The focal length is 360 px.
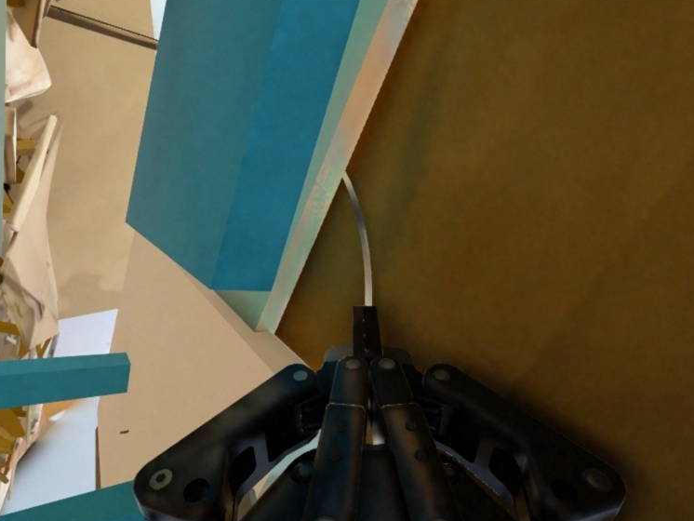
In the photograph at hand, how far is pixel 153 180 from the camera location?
310 millimetres

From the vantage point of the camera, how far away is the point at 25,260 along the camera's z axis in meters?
1.00

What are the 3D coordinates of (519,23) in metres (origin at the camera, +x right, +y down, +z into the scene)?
(0.065, -0.089, 0.136)

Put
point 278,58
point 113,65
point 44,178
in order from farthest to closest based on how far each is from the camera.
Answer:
point 113,65 → point 44,178 → point 278,58

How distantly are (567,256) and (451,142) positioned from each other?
6.8 cm

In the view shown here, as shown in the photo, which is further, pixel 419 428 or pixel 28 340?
pixel 28 340

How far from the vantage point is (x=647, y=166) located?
103 millimetres

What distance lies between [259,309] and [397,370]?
13.4 centimetres

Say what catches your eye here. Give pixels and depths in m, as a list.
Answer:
- beige strip (33, 179): 0.966 m
- pointed beige offcut (36, 296): 1.080 m

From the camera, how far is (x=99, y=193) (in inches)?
51.42

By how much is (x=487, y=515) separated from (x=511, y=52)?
0.15 meters

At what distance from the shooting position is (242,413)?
0.358 feet

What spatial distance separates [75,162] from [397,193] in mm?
1432

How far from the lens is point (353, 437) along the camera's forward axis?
97 millimetres

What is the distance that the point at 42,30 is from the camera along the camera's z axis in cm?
100.8

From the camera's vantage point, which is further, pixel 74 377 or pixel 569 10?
pixel 74 377

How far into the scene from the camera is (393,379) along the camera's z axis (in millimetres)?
122

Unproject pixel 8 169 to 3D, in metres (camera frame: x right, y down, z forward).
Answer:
(-0.848, -0.227, 0.904)
